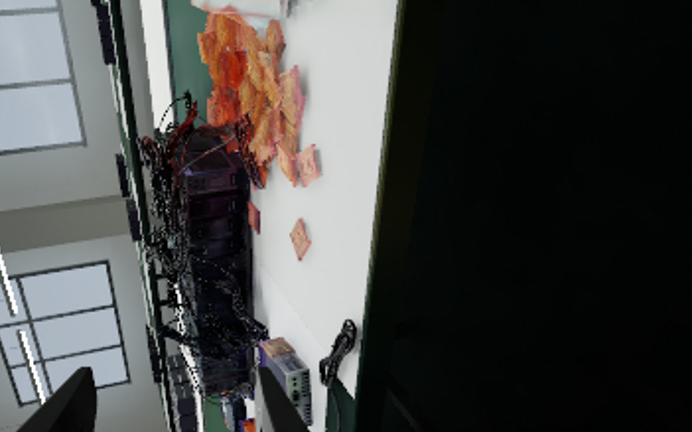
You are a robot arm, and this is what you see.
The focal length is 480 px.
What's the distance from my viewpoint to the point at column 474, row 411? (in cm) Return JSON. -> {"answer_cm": 150.7}
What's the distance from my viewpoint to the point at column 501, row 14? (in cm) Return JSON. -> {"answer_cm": 125.7}
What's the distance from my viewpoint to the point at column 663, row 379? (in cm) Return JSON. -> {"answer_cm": 105.1}
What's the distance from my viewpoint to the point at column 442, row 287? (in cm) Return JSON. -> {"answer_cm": 155.8}
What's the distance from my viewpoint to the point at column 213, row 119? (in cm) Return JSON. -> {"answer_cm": 60.9}
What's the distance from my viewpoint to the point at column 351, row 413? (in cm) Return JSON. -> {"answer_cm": 44.0}
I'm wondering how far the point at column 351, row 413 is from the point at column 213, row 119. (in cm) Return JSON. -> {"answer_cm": 39.2}
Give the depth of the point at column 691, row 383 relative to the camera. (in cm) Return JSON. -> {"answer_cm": 101.2}
